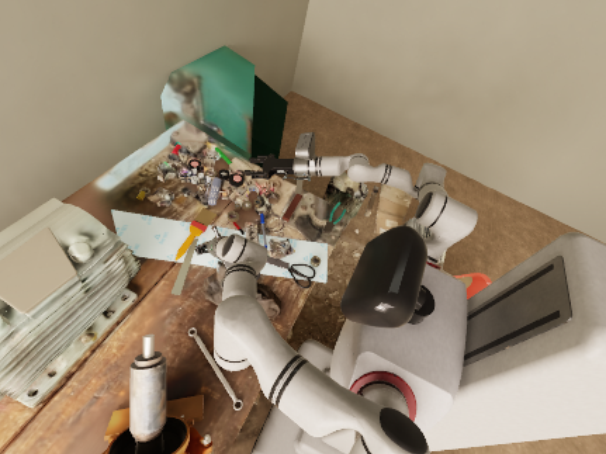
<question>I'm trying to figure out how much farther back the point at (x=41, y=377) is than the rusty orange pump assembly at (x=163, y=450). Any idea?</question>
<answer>4.0 inches.</answer>
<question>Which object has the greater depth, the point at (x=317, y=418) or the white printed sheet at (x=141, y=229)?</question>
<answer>The white printed sheet at (x=141, y=229).</answer>
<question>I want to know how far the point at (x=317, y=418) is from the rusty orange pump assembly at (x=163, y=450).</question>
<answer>15.0 inches.</answer>
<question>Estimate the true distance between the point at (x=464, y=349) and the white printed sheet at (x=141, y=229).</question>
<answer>35.4 inches.</answer>
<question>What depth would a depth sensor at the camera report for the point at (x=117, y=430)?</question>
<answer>26.5 inches.</answer>
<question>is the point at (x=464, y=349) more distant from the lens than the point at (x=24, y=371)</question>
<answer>No.</answer>
